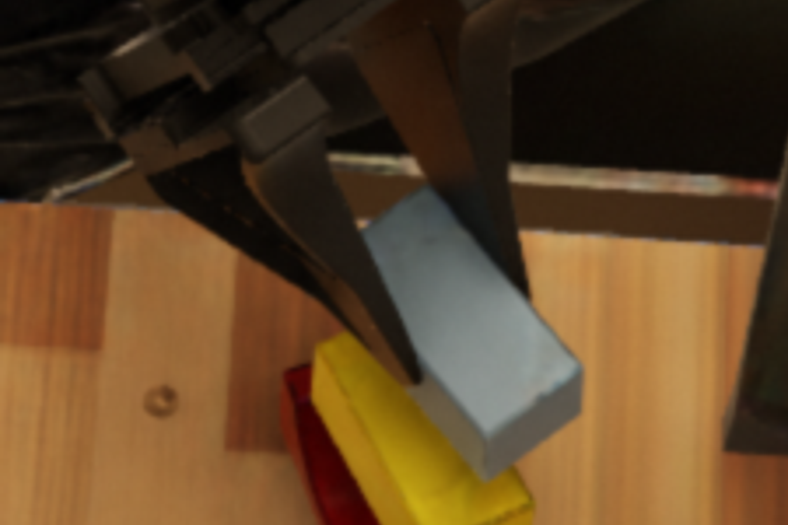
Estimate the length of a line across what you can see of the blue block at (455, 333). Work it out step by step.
Real span ≈ 2.8 cm
Edges: (420, 363), (514, 285)
Apparent span = √((514 - 420)² + (363 - 285)²) = 122 px
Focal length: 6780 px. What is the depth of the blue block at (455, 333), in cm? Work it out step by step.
Distance from the camera = focal length × real span / apparent span = 6780 × 2.8 / 122 = 155.6 cm
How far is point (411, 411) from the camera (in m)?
1.588
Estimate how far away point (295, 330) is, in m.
1.659
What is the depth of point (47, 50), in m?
1.809
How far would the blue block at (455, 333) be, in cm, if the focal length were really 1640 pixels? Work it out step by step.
Distance from the camera = focal length × real span / apparent span = 1640 × 2.8 / 122 = 37.6 cm
